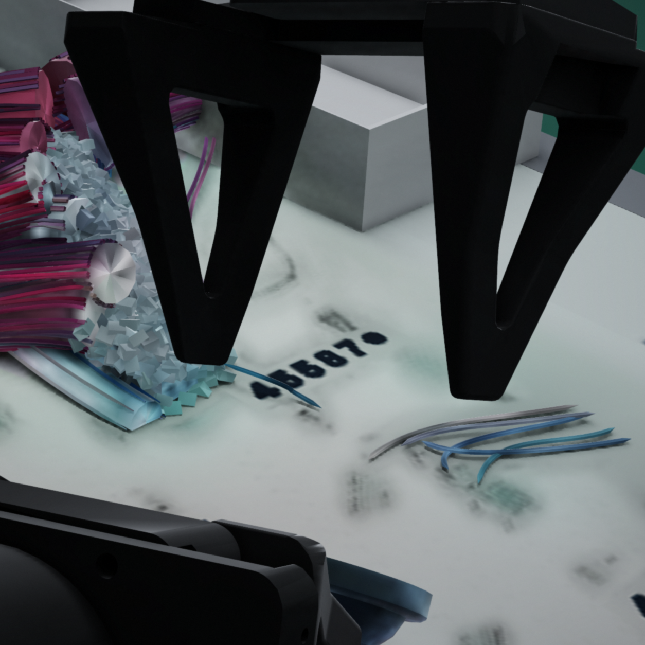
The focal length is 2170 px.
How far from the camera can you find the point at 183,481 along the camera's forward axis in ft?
2.59

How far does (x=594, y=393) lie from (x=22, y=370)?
0.23 m

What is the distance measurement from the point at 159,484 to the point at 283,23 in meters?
0.33

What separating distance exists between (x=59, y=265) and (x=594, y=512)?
227 millimetres

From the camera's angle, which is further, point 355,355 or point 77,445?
point 355,355

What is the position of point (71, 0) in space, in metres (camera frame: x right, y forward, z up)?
(-0.140, 1.205, 0.179)

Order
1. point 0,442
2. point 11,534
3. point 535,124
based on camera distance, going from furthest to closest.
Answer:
1. point 535,124
2. point 0,442
3. point 11,534

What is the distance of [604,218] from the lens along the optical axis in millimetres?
1007

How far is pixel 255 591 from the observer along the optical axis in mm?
327

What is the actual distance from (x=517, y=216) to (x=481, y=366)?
579 mm

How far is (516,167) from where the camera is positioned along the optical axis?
1.05 m

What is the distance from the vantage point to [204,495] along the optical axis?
30.76 inches

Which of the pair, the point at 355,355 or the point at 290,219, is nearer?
the point at 355,355

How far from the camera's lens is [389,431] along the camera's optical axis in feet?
2.71

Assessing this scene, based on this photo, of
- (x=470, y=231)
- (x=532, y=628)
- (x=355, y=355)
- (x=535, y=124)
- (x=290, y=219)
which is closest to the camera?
(x=470, y=231)

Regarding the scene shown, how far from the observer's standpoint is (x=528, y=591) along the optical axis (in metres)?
0.74

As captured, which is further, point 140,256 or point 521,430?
point 140,256

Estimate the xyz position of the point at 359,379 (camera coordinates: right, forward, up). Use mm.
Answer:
(15, 861, -23)

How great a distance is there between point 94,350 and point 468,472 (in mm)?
151

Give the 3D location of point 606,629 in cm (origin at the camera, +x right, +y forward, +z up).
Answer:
(9.5, 72.4, -10.3)

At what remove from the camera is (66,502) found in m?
0.37

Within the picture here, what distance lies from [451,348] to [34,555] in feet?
0.37

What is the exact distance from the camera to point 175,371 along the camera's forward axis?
0.83 meters
